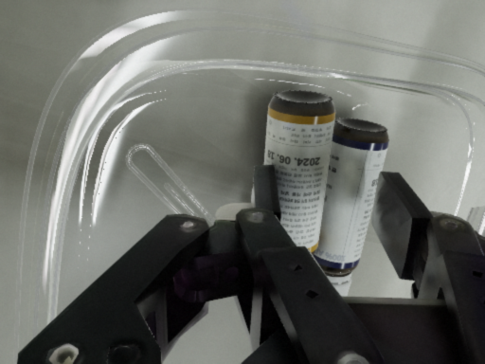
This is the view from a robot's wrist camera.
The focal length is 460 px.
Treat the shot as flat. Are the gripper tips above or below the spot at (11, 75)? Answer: below
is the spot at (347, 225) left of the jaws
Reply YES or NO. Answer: NO
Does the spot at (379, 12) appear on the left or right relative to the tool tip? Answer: right
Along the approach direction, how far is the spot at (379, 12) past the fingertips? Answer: 1.7 inches
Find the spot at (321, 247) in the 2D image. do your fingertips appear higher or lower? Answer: higher
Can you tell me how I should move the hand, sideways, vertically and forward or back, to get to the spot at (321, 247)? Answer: right: 0.2 inches, down: 1.2 inches, forward: 0.4 inches
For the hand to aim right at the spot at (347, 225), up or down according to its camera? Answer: down
